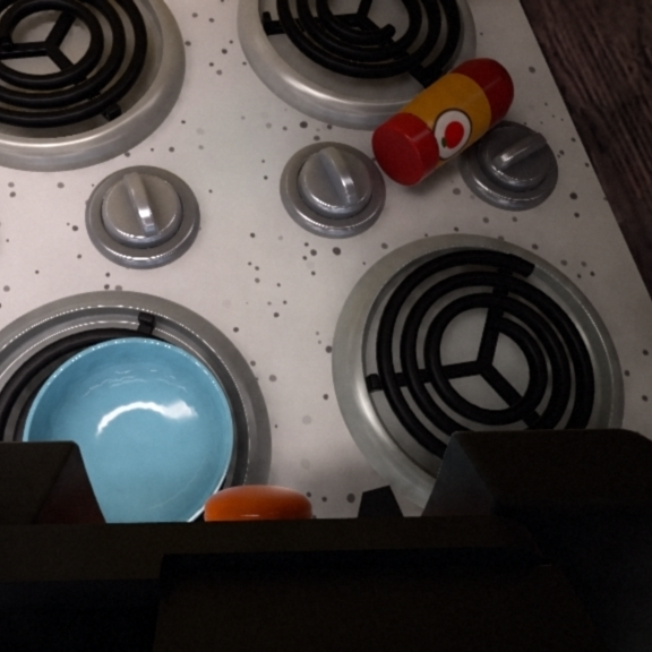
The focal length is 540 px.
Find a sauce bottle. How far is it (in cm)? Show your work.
Position in the image: (464, 120)
Edges: (441, 78), (483, 135)
Span in pixels = sqrt((483 - 441)^2 + (135 - 78)^2) = 71 px
True span: about 3.5 cm
Distance = focal length * true span / span in pixels = 540 * 3.5 / 71 = 26.6 cm
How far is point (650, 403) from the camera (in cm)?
26.3
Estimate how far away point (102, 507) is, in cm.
20.2
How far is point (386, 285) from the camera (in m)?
0.26
